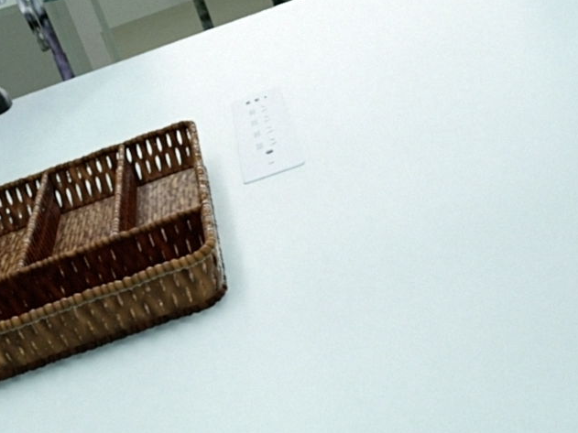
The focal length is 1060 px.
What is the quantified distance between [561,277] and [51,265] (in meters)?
0.385

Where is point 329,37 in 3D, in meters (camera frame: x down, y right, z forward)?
(-0.223, 0.050, 1.325)

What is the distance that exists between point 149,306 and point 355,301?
14.8cm

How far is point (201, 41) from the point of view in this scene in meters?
1.545

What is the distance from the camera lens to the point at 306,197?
88.2 cm

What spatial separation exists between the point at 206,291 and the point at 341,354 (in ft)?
0.459

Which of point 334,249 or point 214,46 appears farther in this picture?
point 214,46

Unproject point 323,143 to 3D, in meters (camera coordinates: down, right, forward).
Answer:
(-0.068, 0.032, 0.986)

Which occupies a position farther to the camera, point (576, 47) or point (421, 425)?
point (576, 47)

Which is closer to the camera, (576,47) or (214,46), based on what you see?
(576,47)

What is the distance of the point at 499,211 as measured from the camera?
2.452 ft

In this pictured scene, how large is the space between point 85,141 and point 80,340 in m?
0.552

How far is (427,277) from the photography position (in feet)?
2.277

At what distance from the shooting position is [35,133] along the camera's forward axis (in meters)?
1.378

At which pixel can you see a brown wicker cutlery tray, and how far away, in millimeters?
(7, 300), 817 millimeters

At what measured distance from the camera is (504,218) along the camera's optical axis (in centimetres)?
73.5

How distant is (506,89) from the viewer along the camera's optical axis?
960 mm

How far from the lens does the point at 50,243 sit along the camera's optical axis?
0.948 metres
